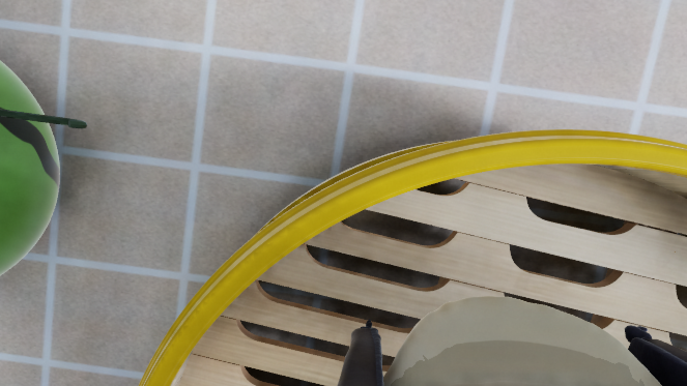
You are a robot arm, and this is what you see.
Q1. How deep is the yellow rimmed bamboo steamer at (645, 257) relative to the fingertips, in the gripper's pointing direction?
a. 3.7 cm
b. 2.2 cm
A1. a. 3.7 cm

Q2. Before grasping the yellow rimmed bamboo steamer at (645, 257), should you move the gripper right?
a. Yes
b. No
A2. a. Yes

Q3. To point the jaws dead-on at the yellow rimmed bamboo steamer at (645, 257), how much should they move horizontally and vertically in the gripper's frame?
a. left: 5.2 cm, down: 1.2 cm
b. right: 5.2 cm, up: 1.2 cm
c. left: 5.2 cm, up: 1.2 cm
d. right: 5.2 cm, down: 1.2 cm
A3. b. right: 5.2 cm, up: 1.2 cm

